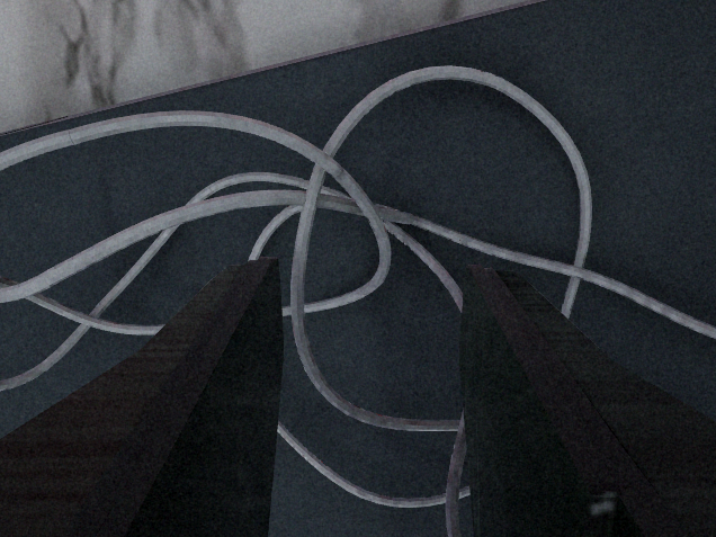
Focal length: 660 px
> The thin white cable at (164, 221) is how far from the camera? In cm, please.
~9.9cm.
> Which would the camera see as farther away: pixel (535, 438) or pixel (471, 164)?
Pixel (471, 164).
> Which lies at the greater depth: pixel (493, 482) or pixel (355, 428)?
Pixel (355, 428).
> Report the depth value at pixel (518, 403). In cm, please.
~6.4cm.
> Checking: how far is pixel (70, 297) from my camera right now? In cm, please.
~18.8cm.
> At what distance from the camera does pixel (378, 420) appear? In cm, please.
~12.5cm.
> I'm wondering how far pixel (518, 403) is from the thin white cable at (164, 221). In cm, please.
~6.0cm.
> distance from pixel (70, 297) to pixel (493, 482)? In cm, please.
~15.1cm.
